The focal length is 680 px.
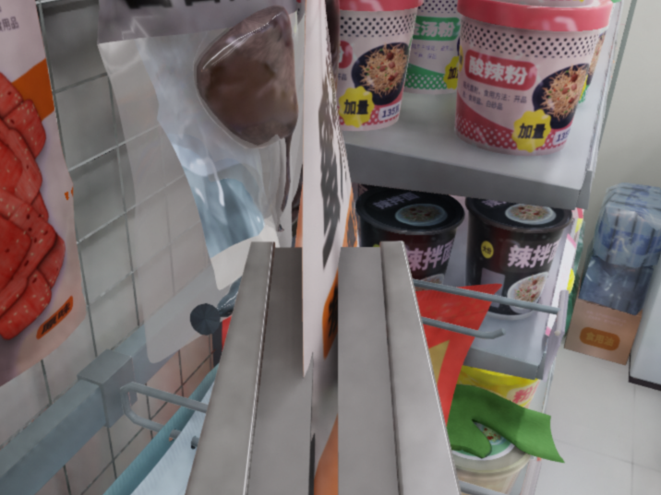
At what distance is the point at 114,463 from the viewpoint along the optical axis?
56.4 cm

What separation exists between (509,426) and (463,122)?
1.139 feet

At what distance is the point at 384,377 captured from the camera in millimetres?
99

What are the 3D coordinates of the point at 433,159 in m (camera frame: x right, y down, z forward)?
(0.078, -0.067, 0.513)

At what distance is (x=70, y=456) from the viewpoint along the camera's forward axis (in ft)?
1.271

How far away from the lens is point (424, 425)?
0.091m

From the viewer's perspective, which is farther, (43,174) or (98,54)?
(98,54)

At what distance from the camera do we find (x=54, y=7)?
1.288 ft

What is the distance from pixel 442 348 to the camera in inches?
22.53

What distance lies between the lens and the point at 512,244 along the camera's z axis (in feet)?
1.928

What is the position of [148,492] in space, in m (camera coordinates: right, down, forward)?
(-0.099, 0.134, 0.372)

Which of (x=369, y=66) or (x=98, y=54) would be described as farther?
(x=369, y=66)

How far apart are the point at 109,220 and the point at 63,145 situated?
75mm

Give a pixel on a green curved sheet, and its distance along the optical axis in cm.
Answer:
(510,415), 72.1 cm

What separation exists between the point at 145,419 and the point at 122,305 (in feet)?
0.419

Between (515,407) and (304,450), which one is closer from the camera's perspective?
(304,450)

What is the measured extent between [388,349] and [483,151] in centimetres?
45.6

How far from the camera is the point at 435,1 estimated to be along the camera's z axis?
61.2cm
